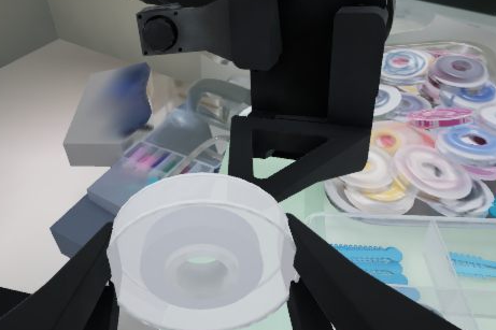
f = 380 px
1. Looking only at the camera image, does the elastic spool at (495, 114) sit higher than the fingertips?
Yes.
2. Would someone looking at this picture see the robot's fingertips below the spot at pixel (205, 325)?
No.
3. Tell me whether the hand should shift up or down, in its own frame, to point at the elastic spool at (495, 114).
It's down in the gripper's frame.
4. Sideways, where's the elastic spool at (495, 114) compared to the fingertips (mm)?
Estimate: 270 mm right.
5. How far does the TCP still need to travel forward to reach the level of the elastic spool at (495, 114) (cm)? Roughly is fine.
Roughly 21 cm.
